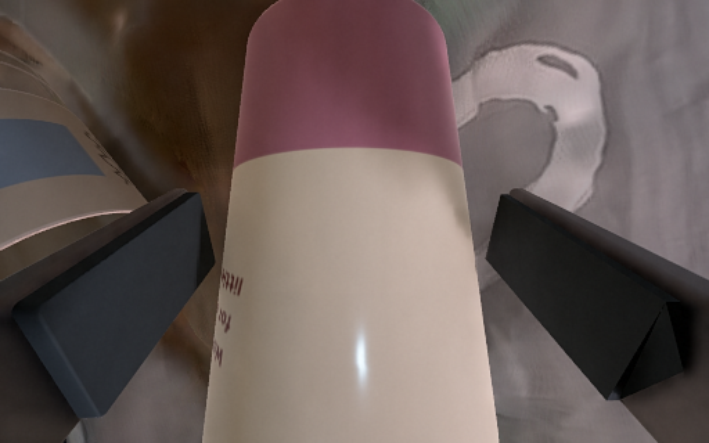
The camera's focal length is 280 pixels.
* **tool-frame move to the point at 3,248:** 11.8 cm to the left, then 1.4 cm down, then 1.8 cm forward
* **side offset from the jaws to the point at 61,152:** 12.1 cm to the left
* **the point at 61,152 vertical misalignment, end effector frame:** 1.0 cm up
